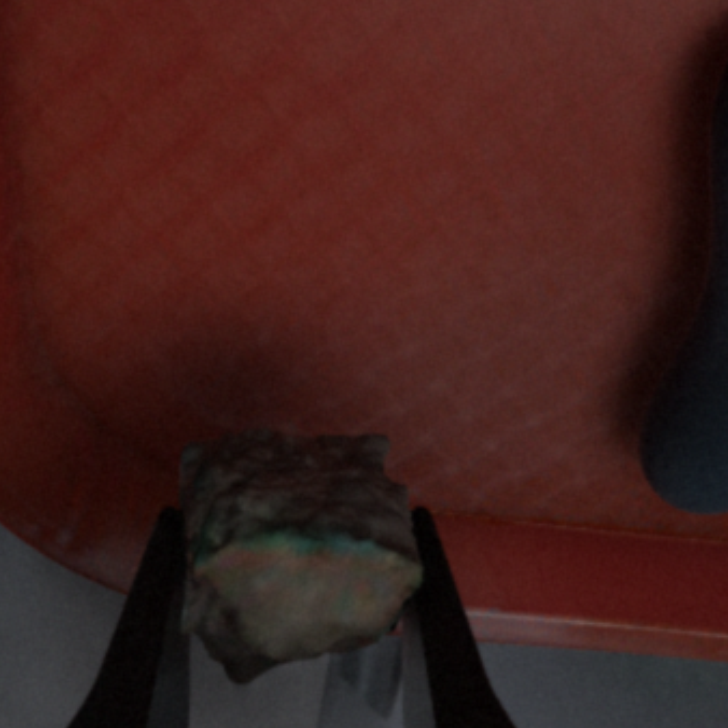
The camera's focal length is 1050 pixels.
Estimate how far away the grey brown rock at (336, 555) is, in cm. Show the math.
Actual size ≈ 2.8 cm
Opposite edges: (187, 555), (420, 555)
Size in the image = 420 - 187 = 233 px
Depth = focal length × actual size / size in the image = 1050 × 2.8 / 233 = 12.6 cm
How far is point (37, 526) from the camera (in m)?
0.180
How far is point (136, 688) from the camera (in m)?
0.116
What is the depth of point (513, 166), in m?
0.150
